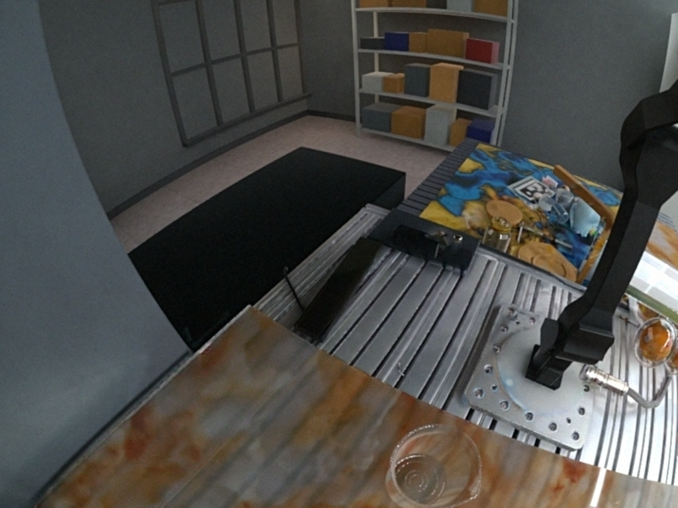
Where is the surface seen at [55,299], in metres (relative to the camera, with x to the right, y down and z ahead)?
(-0.344, 0.055, 0.268)

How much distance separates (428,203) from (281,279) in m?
0.552

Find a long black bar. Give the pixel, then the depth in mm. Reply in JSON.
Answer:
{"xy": [336, 304], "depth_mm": 538}

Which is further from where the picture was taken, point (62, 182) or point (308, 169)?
point (308, 169)

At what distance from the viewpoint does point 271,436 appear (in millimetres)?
384

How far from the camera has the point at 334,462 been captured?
0.355 metres

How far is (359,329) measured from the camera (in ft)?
1.712

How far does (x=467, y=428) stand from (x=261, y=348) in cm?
34.9

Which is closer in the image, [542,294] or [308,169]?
[542,294]

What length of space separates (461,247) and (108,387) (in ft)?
2.353

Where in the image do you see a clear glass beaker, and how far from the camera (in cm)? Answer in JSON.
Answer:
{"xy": [442, 464], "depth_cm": 32.8}

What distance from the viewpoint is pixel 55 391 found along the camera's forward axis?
0.916 feet

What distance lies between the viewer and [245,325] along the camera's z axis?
1.756 ft

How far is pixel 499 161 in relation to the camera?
1.224 meters

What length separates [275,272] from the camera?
0.721 m

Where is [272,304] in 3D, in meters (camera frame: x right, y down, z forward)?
(-0.124, 0.095, 0.571)

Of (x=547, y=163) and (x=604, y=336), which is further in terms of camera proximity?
(x=547, y=163)

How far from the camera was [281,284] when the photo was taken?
0.609 m

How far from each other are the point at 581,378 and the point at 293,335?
47.8cm
